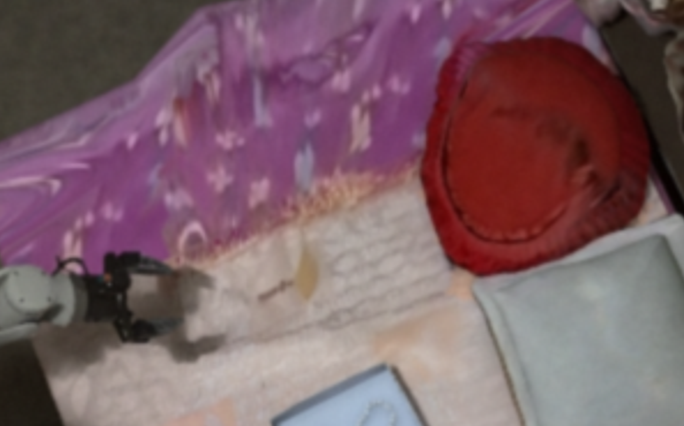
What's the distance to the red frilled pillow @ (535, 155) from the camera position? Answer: Approx. 4.36 metres.
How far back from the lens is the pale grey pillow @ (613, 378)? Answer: Approx. 4.18 metres.
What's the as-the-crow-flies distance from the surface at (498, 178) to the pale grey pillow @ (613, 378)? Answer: Approx. 0.40 metres.
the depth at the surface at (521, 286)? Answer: Approx. 4.31 metres.
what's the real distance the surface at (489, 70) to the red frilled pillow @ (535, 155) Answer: Approx. 0.18 metres.
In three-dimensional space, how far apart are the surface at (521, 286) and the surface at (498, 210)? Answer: Approx. 0.13 metres.
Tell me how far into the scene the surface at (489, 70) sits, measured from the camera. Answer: Approx. 4.43 metres.
